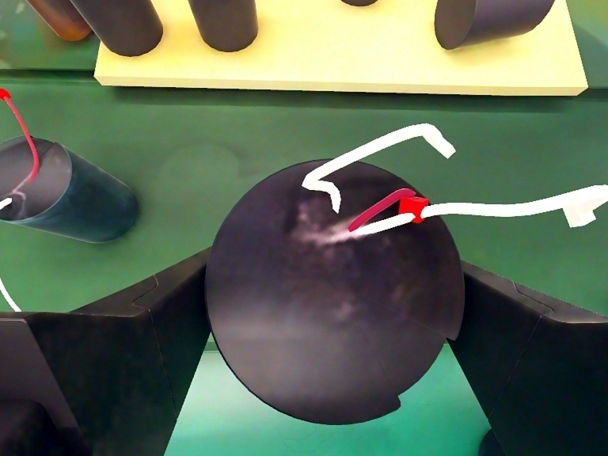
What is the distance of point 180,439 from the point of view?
248 millimetres

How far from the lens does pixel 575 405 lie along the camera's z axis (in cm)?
5.4

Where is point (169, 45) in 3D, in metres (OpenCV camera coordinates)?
(-0.165, -0.223, 0.327)

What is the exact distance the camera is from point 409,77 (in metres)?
0.332

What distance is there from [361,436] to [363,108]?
0.375 m

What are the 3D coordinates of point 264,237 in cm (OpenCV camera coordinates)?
(-1.1, 0.3, 7.8)

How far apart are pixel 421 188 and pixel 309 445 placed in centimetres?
30.5

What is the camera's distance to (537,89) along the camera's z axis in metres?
0.342

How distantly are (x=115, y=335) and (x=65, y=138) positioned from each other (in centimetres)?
40.8

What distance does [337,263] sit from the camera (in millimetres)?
77

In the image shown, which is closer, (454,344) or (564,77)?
(454,344)

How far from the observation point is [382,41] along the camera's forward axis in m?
0.342

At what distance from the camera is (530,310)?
6.2cm

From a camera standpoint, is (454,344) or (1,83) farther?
(1,83)

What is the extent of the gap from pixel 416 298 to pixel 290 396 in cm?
4.4

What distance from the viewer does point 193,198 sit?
0.322 meters

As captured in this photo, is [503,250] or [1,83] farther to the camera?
[1,83]
